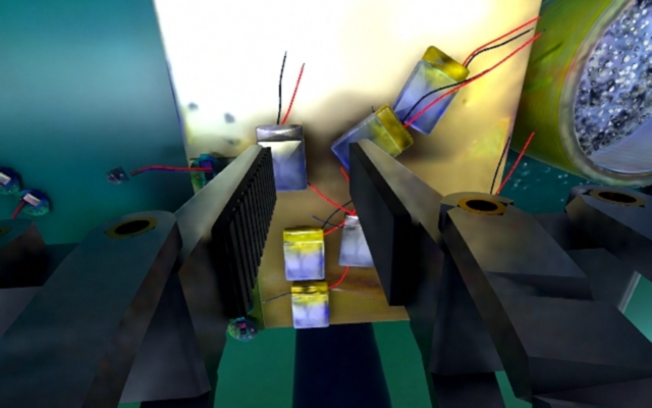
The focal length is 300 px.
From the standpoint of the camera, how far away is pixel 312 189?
13.9cm

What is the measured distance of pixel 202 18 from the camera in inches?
4.34

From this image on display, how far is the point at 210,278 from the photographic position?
0.048 metres

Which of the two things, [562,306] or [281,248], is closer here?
[562,306]

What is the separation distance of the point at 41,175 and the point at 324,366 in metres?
0.482

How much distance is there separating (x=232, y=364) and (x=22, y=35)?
1408mm

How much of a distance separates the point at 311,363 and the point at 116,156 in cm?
48.9

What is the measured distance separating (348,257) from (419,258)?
0.102m

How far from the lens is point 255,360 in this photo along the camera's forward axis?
1.287m

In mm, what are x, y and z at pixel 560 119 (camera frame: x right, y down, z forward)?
(94, -34, 119)

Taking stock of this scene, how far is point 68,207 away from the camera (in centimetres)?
18.1

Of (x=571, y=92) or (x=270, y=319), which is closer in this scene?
(x=571, y=92)

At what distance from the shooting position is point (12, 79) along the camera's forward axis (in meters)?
0.152

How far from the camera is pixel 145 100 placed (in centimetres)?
15.9

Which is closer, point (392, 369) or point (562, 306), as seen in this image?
point (562, 306)

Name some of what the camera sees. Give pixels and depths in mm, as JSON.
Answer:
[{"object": "silver battery", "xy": [304, 296], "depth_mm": 158}]

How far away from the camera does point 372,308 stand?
6.72 inches

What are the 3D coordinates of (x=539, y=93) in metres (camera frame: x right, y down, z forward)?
(0.091, -0.047, 0.126)
